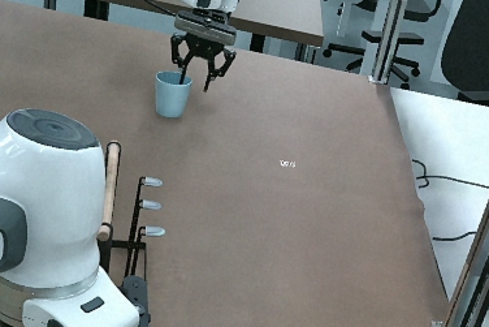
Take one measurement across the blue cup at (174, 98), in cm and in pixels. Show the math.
Physical size ≈ 10.7 cm
Opposite edges: (174, 71), (174, 118)
Apparent size = 118 - 71 = 47 px
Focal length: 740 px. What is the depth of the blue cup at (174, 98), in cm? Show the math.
Depth = focal length × physical size / apparent size = 740 × 10.7 / 47 = 168.5 cm
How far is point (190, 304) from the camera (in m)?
1.076
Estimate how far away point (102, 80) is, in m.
1.711
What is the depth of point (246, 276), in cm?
116.7
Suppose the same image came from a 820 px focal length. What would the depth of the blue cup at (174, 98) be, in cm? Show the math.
Depth = focal length × physical size / apparent size = 820 × 10.7 / 47 = 186.7 cm
